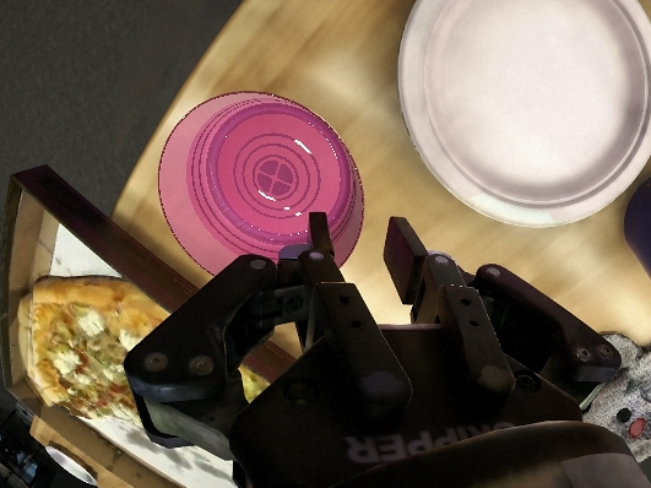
The cardboard pizza box at pixel (x=42, y=191) is more remote from the camera than the white plate at pixel (x=492, y=43) by 7.5 cm.
In the real scene, the cardboard pizza box at pixel (x=42, y=191) and the white plate at pixel (x=492, y=43) are separated by 32.0 cm, point to point.
The camera sees the spot at (x=365, y=402) at a depth of 6.7 cm.
The distance of the spot at (x=565, y=234) from the spot at (x=44, y=405) is about 72.4 cm.
The z-distance from the camera to the spot at (x=83, y=247) is 29.9 cm.
